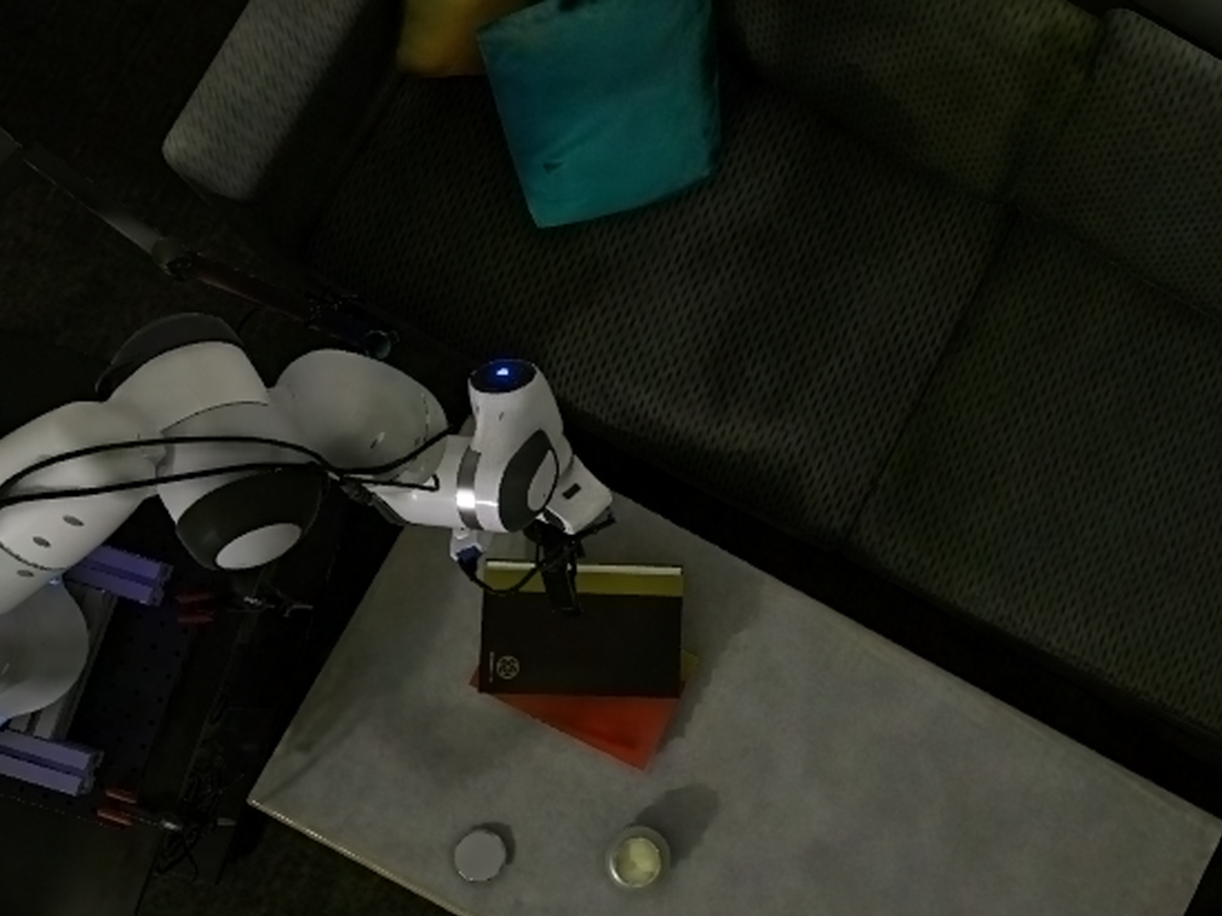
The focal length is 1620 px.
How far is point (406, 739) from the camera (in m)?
2.026
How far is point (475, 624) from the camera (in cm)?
205.1
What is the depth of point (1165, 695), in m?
2.181
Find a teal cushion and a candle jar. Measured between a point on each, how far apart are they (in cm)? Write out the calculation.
Teal cushion: at (630, 131), depth ~ 200.8 cm
Candle jar: at (630, 866), depth ~ 198.3 cm
Offset across the image ~ 90.4 cm
Depth offset = 200.8 - 198.3 = 2.5 cm
Straight-line distance = sqrt(offset across the image**2 + depth offset**2) = sqrt(90.4**2 + 2.5**2) = 90.4 cm
